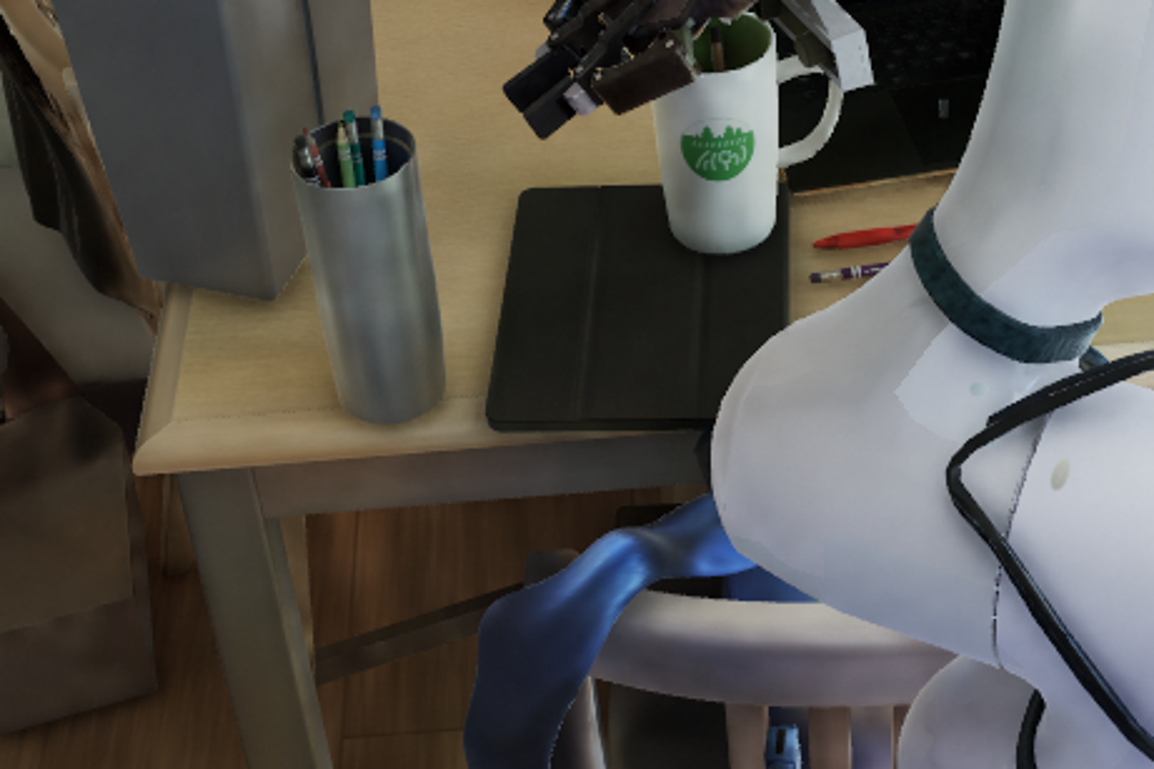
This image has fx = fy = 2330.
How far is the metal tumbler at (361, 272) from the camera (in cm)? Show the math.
Physical size ≈ 7.6 cm
Endpoints: (313, 282), (432, 258)
Size in the image = √((432 - 313)² + (282 - 258)²) = 121 px
Distance from the camera = focal length · physical size / size in the image = 2330 · 7.6 / 121 = 146.3 cm
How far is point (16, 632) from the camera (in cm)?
229.3
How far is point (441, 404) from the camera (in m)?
1.52
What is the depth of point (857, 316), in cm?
83.3
